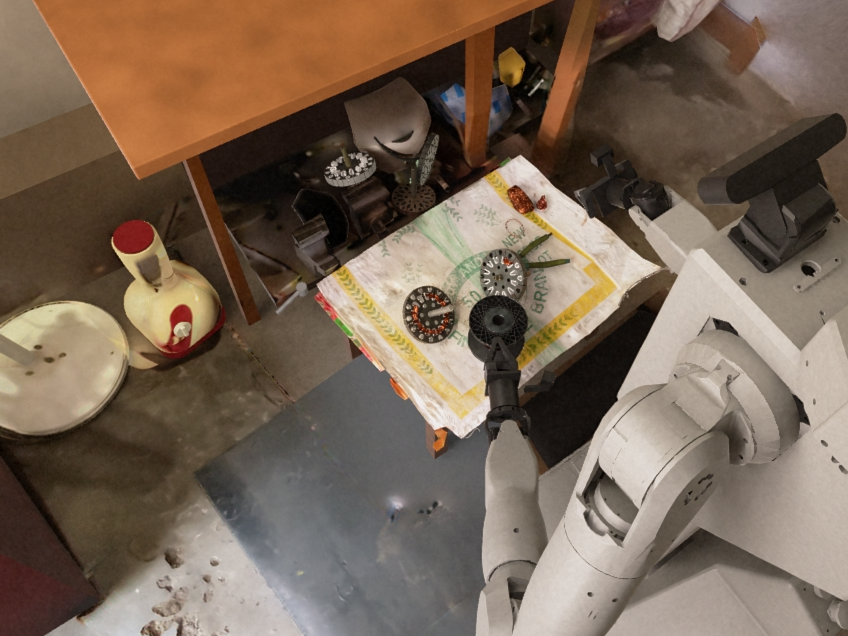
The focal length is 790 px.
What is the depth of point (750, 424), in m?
0.827
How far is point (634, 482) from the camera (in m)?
0.811
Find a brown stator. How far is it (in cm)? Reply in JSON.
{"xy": [408, 199], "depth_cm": 197.2}
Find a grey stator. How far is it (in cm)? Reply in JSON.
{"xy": [506, 281], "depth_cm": 171.5}
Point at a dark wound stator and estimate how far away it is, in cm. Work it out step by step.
Location: (425, 316)
Edge pixels: (422, 286), (434, 343)
Apparent size = √((434 − 422)² + (343 − 286)²) = 58 px
True size ≈ 12.4 cm
Distance from the camera = focal length × true size / apparent size = 790 × 12.4 / 58 = 168.9 cm
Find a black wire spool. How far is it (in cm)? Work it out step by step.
Location: (486, 314)
Edge pixels: (470, 329), (527, 329)
Apparent size = 527 − 470 = 57 px
True size ≈ 11.6 cm
Distance from the camera = focal length × true size / apparent size = 790 × 11.6 / 57 = 160.8 cm
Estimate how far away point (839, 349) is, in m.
0.718
